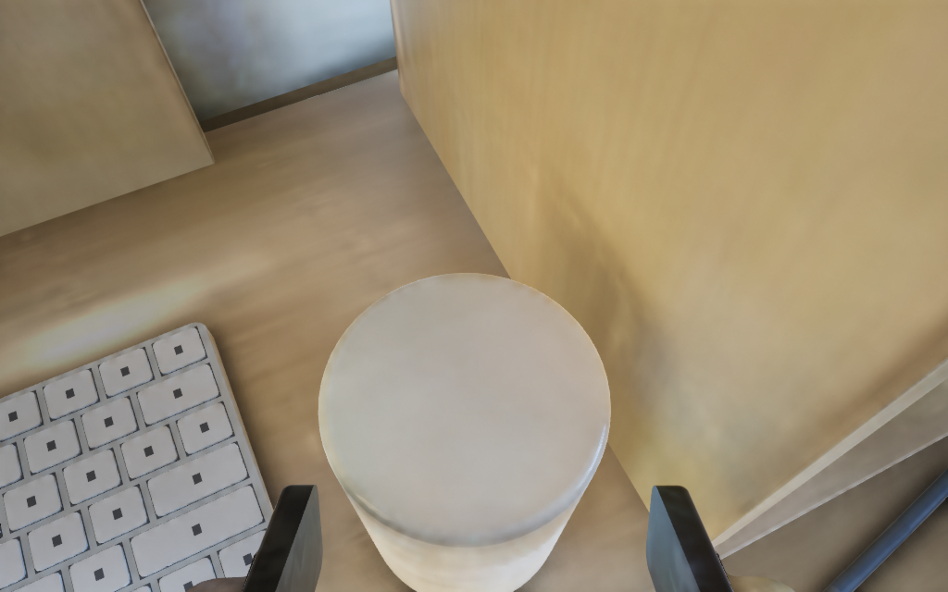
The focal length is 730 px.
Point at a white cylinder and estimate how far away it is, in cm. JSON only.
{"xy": [430, 413], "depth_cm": 15.8}
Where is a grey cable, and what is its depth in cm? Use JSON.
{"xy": [890, 536], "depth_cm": 24.9}
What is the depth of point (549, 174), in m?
0.208
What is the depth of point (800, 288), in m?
0.124
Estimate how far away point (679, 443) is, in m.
0.196
